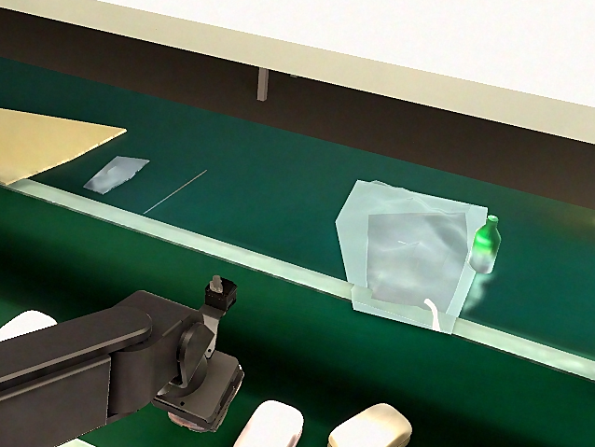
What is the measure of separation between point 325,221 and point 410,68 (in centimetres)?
80.4

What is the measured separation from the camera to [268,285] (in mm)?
1038

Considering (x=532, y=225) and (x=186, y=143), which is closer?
(x=532, y=225)

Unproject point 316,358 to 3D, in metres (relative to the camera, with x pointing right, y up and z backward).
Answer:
(0.025, -0.178, -0.910)

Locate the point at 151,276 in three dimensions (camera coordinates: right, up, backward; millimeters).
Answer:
(-218, -79, -1029)

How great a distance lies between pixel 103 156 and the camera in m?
1.338

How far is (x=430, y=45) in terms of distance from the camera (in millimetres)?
447

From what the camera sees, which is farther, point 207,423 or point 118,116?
point 118,116

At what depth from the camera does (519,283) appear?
109.7 cm

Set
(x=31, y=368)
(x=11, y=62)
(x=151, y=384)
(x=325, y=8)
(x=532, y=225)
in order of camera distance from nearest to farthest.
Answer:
(x=31, y=368)
(x=325, y=8)
(x=151, y=384)
(x=532, y=225)
(x=11, y=62)

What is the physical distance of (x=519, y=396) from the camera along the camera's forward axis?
34.88 inches

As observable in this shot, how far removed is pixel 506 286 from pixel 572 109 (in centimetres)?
74.4

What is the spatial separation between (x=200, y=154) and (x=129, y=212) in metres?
0.261

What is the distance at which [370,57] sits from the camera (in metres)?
0.414

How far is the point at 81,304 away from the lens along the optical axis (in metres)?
0.959

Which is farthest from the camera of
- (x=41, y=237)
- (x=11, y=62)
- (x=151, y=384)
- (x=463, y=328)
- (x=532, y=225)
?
(x=11, y=62)

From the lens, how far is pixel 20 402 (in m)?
0.453

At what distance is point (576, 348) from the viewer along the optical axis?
972mm

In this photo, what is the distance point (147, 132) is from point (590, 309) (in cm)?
91.3

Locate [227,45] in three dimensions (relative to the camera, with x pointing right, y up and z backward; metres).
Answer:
(-0.045, 0.114, -0.445)

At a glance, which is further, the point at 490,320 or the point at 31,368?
the point at 490,320

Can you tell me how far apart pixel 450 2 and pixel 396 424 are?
456 millimetres

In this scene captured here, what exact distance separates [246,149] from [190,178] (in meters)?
0.172
